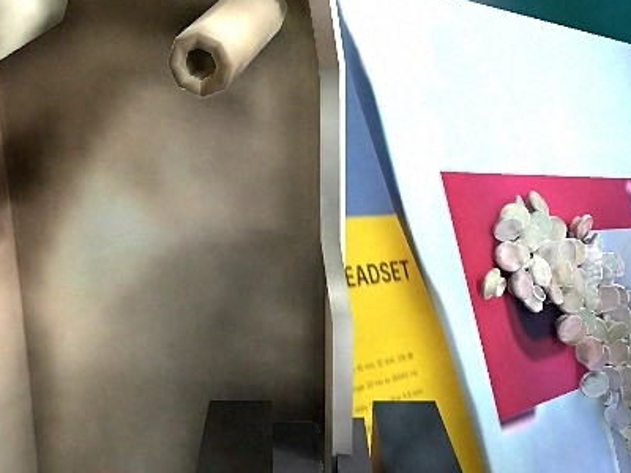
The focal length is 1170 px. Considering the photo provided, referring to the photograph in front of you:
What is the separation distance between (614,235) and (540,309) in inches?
4.13

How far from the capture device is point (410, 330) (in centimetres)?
35.3

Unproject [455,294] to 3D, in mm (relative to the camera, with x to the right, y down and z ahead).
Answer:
(45, 19, 383)

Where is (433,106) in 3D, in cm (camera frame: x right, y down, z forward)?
(4.0, -4.5, 40.3)

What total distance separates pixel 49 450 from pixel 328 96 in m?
0.035

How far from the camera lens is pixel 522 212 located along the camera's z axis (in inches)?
16.49

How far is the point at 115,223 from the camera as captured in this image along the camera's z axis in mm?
77

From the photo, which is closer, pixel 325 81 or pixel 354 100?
pixel 325 81

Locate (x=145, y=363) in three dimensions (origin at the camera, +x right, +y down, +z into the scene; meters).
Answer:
(-0.012, 0.009, 0.080)

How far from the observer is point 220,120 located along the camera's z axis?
7.2 centimetres

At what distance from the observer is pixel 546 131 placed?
47.8 cm

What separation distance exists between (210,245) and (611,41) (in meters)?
0.525

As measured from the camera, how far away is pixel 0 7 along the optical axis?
6.3cm

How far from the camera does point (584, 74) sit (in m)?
0.530

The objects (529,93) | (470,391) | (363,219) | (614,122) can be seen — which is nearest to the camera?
(363,219)

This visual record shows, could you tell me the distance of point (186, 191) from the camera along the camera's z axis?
2.94 inches

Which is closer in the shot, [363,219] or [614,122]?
[363,219]

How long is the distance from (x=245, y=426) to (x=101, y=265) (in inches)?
0.59

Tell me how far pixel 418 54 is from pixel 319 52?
343mm

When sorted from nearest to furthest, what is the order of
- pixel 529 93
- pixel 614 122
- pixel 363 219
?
pixel 363 219 < pixel 529 93 < pixel 614 122

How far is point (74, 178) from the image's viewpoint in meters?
0.076

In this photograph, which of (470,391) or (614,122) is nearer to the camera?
(470,391)

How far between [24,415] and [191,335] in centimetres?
1.4
